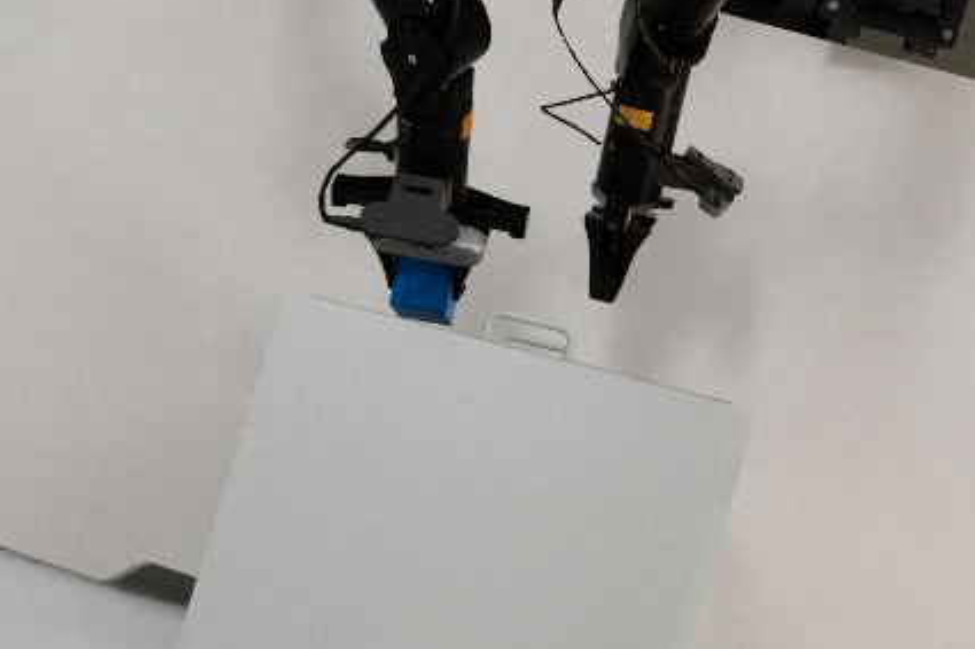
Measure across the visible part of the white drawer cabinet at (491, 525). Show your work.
Real span ~ 33.9 cm
Edges: (236, 450), (708, 590)
Span in pixels = sqrt((708 - 236)**2 + (590 - 450)**2) = 492 px
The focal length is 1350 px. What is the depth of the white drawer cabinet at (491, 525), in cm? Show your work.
Distance from the camera = focal length * real span / span in pixels = 1350 * 33.9 / 492 = 93.0 cm
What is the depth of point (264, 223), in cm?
131.8
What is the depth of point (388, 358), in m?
0.942
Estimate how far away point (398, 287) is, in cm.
111.1
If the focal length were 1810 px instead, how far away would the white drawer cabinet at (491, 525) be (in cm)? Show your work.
Distance from the camera = focal length * real span / span in pixels = 1810 * 33.9 / 492 = 124.7 cm
